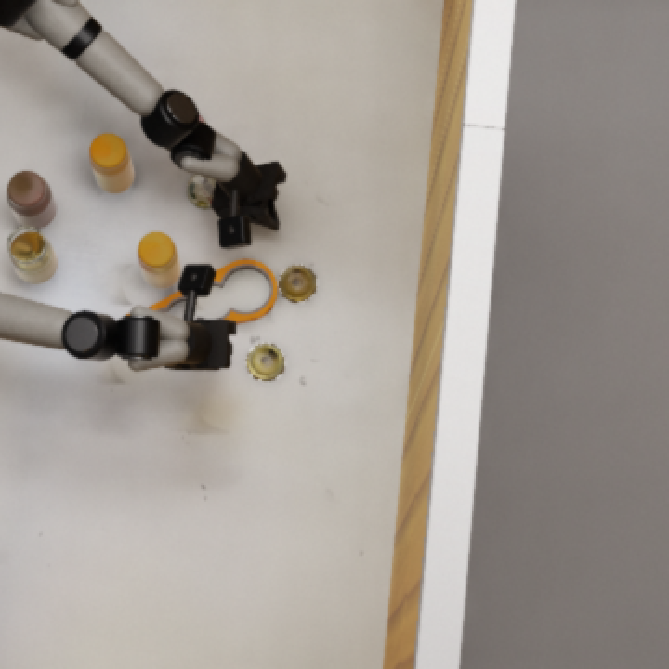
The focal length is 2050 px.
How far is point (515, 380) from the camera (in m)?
3.79
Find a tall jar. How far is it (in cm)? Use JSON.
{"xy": [112, 155], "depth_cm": 291.6}
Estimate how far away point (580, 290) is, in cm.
382.9
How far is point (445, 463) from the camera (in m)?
1.90
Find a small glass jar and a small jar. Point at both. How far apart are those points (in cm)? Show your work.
Small glass jar: pixel (32, 248), depth ≈ 293.0 cm
Small jar: pixel (41, 209), depth ≈ 294.3 cm
Gap across the image ≈ 5.7 cm
Depth gap = 294.3 - 293.0 = 1.3 cm
Total distance = √(gap across the image² + depth gap²) = √(5.7² + 1.3²) = 5.8 cm
